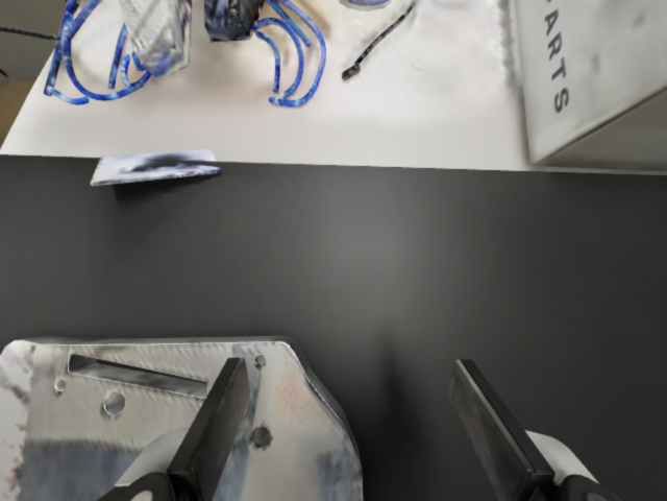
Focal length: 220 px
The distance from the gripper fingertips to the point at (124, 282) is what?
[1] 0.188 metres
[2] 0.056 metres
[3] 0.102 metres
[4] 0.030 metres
1
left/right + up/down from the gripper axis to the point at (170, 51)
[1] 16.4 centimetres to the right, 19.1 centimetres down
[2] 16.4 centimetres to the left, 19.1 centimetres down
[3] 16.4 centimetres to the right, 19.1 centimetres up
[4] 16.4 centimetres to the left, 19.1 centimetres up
4
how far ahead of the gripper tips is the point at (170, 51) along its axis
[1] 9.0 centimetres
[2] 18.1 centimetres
2
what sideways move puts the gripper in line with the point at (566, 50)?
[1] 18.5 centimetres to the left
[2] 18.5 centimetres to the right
2
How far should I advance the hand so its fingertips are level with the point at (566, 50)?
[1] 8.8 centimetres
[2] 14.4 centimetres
2
